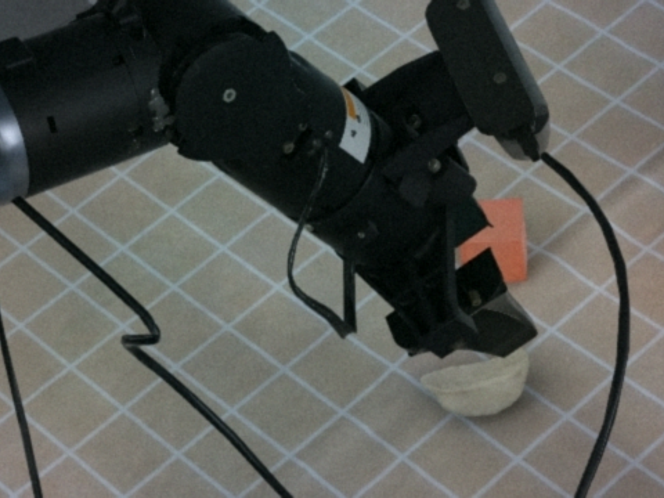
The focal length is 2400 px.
**Has the white dumpling near (506, 382) got more than 3 m of space between it and the camera? Write 1 for yes and 0 for no.**
0

**Give me the range from the camera to the spot at pixel (36, 436).**
1.33 m

**camera to the spot at pixel (617, 198) distance pls**
1.39 m

**Find the distance between the spot at pixel (422, 71) and the camera.**
1.01 m

**So how far away from us is the spot at pixel (414, 436) in this picture?**
1.29 m

**Compute the norm of the vector from the white dumpling near (506, 382) to the spot at pixel (565, 375).**
0.04 m

**What is the true 3D distance from the spot at pixel (36, 436) to the spot at pixel (291, 358)?**
0.15 m

**Check: the spot at pixel (565, 375) nearer than 3 m to camera? Write 1 for yes and 0 for no.**
1

